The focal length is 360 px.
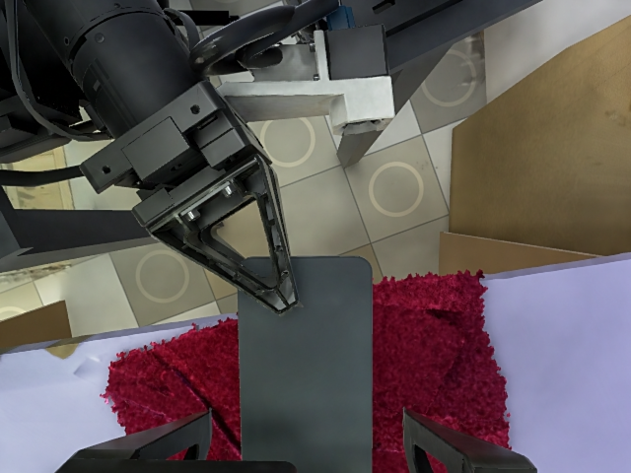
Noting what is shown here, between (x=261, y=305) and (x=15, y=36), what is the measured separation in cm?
15.7

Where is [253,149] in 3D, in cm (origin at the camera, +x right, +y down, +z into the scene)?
(-2.8, -4.0, 16.5)

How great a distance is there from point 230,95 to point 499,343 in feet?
0.794

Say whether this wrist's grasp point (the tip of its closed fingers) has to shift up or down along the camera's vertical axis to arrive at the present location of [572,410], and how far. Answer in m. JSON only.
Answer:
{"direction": "down", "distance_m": 0.036}

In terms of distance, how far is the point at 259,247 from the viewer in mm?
1138

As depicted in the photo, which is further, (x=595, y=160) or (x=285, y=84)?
(x=595, y=160)

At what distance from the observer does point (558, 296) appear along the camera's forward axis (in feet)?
0.851

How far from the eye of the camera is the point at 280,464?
0.332 ft

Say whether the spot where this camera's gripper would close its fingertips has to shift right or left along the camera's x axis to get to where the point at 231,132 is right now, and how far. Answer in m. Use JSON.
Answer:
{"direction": "left", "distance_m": 0.031}

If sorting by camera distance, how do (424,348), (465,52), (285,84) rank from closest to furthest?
1. (285,84)
2. (424,348)
3. (465,52)

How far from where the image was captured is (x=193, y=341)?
259mm

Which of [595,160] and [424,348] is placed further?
[595,160]

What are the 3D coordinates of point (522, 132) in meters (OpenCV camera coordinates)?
(0.431, -0.217, 0.760)

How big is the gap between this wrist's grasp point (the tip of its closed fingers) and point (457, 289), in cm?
14.0

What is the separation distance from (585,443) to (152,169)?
13.37 inches

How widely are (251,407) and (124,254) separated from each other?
1.102m

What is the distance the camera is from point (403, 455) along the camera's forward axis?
0.862 feet

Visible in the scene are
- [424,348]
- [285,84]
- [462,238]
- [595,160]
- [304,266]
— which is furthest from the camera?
[462,238]

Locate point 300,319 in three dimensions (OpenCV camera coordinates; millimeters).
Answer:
(-8, 44, 193)

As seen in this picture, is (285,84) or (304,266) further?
(304,266)

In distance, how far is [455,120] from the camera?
3.638 ft

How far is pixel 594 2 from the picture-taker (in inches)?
26.41

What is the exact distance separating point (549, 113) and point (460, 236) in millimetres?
371

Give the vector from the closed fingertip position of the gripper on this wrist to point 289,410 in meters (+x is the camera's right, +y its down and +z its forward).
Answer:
(-0.010, 0.003, 0.018)

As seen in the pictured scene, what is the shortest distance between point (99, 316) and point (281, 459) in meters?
1.176

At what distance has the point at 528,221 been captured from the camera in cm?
73.4

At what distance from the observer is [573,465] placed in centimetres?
26.8
